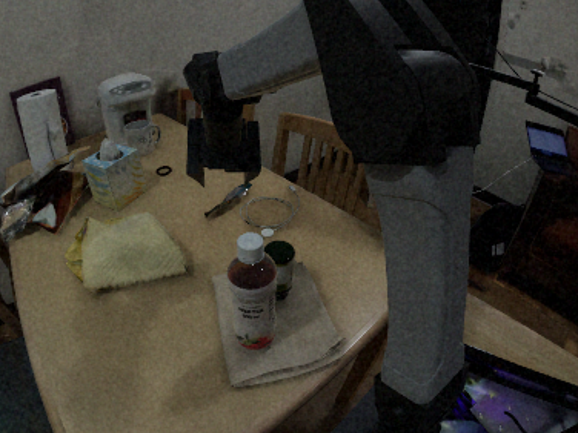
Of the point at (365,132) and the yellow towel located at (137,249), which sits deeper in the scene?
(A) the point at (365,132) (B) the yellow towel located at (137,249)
(B) the yellow towel located at (137,249)
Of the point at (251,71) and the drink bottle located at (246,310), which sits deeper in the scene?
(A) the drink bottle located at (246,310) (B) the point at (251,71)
(A) the drink bottle located at (246,310)
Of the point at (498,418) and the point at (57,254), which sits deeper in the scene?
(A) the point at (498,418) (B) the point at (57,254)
(B) the point at (57,254)
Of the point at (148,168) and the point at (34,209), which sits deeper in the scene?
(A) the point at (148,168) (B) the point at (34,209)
(A) the point at (148,168)
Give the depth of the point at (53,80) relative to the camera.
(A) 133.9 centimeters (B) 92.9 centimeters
(B) 92.9 centimeters
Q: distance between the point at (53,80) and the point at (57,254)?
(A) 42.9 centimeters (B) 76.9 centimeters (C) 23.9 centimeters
(B) 76.9 centimeters
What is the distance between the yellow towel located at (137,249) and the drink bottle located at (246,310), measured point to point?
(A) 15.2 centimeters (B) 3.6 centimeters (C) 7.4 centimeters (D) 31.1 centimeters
(D) 31.1 centimeters
